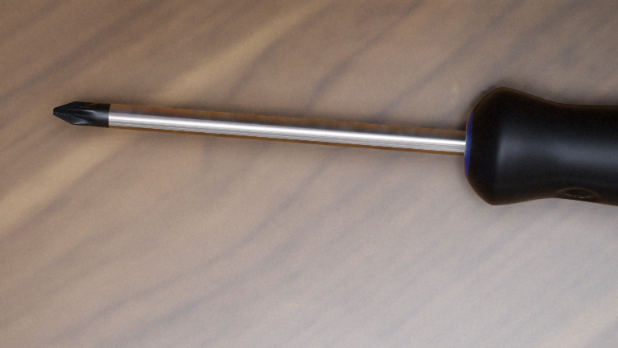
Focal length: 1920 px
So how far away from us is the screwdriver seen at <534, 155> in this picture (cm)? No need to be exact.
45 centimeters
The surface at <51, 152> to the screwdriver seen at <534, 155>, how far (cm)? No need to be exact.
12 centimeters
What's the camera's distance to the surface at <2, 163> (cm)? No need to be exact.
48 centimeters
Depth of the surface at <230, 186> from the viewer (cm)? No need to be exact.
48 centimeters
